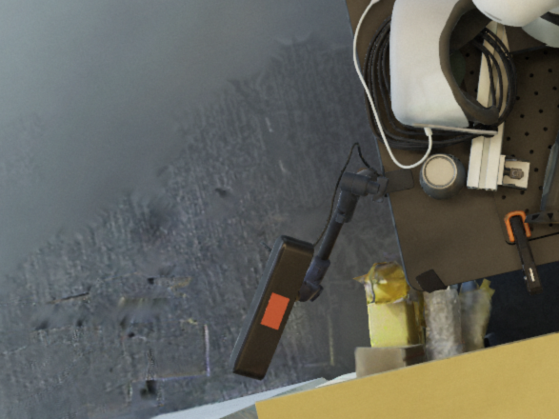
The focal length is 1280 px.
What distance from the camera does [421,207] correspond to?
178.2 centimetres

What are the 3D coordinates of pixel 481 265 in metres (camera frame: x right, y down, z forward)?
(0.276, 0.076, 1.761)

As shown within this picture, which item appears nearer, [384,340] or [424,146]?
[424,146]

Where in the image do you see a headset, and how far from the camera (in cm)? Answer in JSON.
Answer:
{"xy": [439, 32], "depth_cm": 163.3}

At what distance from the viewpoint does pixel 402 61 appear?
163.6 centimetres

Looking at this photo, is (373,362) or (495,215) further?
(373,362)

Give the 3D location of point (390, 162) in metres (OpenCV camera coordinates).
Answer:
(0.156, -0.066, 1.794)

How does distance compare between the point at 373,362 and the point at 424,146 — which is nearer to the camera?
the point at 424,146

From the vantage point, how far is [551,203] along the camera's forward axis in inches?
66.87

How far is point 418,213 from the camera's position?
178.2 centimetres

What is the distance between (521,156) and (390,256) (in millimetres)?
488

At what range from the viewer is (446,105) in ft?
5.363

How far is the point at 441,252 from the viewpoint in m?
1.773

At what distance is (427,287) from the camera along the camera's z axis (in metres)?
1.773

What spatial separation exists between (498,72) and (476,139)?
3.67 inches

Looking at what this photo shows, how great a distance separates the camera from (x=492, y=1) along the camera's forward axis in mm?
1350

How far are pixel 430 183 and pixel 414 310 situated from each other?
536 millimetres

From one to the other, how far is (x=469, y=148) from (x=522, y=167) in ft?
0.257

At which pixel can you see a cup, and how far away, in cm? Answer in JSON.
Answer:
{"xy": [438, 169], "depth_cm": 171.2}
